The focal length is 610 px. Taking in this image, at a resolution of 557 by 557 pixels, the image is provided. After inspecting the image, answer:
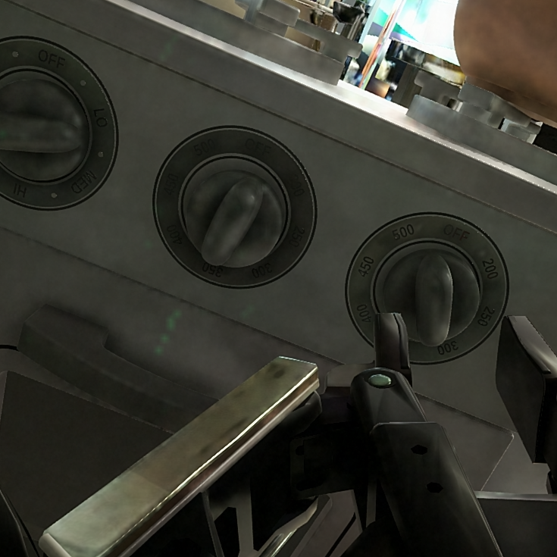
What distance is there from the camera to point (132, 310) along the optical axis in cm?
23.5

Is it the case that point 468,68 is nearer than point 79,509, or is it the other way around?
point 79,509

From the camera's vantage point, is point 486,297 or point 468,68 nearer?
point 486,297

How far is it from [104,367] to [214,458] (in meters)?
0.135

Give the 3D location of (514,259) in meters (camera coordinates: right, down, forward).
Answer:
(0.084, -0.007, 0.212)

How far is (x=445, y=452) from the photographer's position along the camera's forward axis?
0.090 m

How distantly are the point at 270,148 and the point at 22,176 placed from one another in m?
0.091

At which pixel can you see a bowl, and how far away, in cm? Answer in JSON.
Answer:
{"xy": [513, 5], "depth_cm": 25.3}

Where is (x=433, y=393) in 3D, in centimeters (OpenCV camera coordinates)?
(6.0, 4.5, 23.2)

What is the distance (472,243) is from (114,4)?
0.143 m

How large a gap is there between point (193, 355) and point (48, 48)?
0.391 ft

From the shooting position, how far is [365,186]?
21.0 centimetres

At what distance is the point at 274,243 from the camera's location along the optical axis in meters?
0.213

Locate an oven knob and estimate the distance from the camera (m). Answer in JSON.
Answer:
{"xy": [442, 305], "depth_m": 0.196}

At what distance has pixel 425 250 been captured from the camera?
21.2 centimetres

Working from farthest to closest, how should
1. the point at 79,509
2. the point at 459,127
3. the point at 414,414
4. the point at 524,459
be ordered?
the point at 524,459 > the point at 459,127 > the point at 414,414 > the point at 79,509

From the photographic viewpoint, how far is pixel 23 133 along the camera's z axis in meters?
0.198

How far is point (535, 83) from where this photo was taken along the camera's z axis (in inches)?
10.26

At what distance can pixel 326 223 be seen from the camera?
0.216 metres
